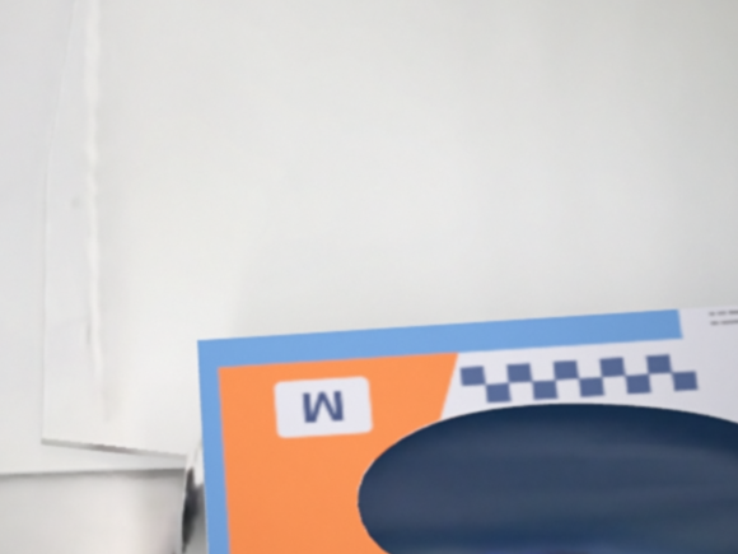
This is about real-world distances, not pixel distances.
Q: distance between the spot at (x=510, y=29) and the spot at (x=710, y=101)? 0.06 m
The spot at (x=66, y=291) — depth? 1.22 m
Estimate depth: the spot at (x=84, y=380). 1.20 m
How far is the spot at (x=56, y=451) from where the picture was taken? 1.19 m
